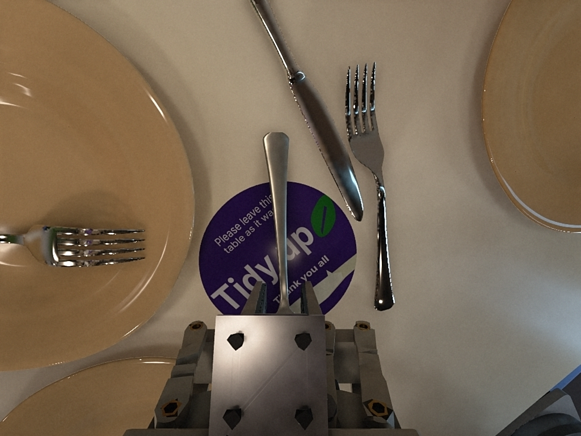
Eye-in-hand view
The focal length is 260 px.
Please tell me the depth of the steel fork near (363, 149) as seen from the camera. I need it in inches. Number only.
7.6
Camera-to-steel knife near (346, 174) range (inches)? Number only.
7.8
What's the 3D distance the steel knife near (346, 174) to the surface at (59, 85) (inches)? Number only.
7.4
